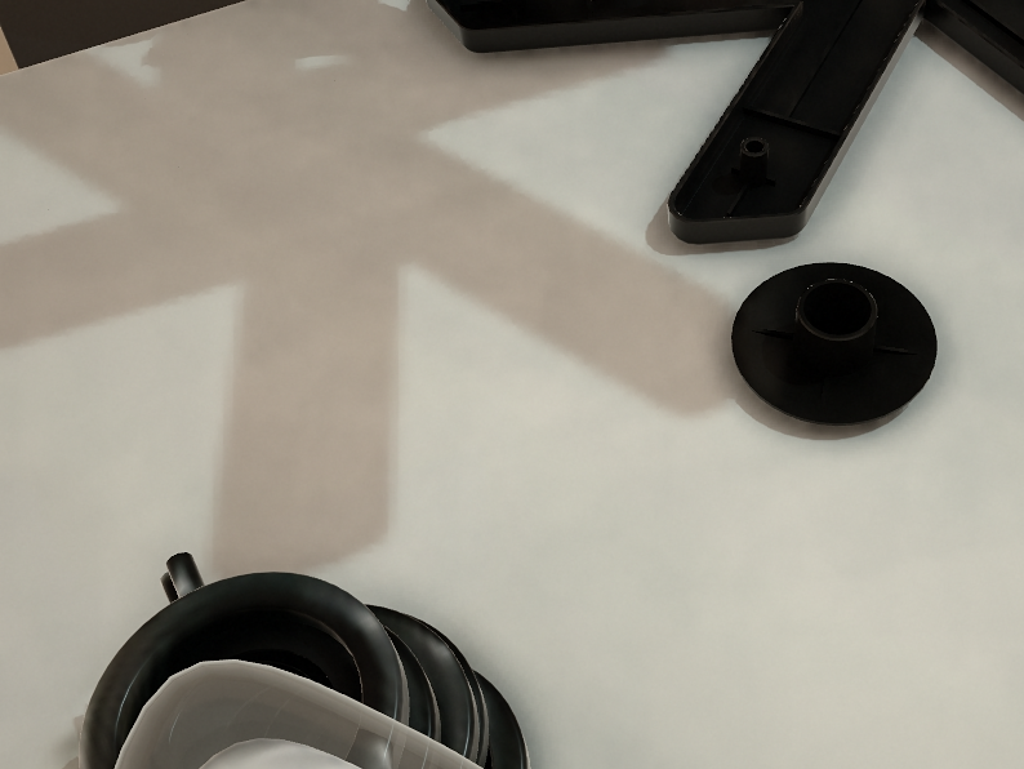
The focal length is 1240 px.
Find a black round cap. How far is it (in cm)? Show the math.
Position in the image: (844, 339)
Edge pixels: (731, 343), (937, 343)
Size in the image = 937 - 731 = 206 px
Actual size ≈ 5.1 cm
Depth = focal length * actual size / size in the image = 1240 * 5.1 / 206 = 30.7 cm
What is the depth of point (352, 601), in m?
0.222
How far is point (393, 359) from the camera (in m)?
0.315
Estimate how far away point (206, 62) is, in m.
0.385
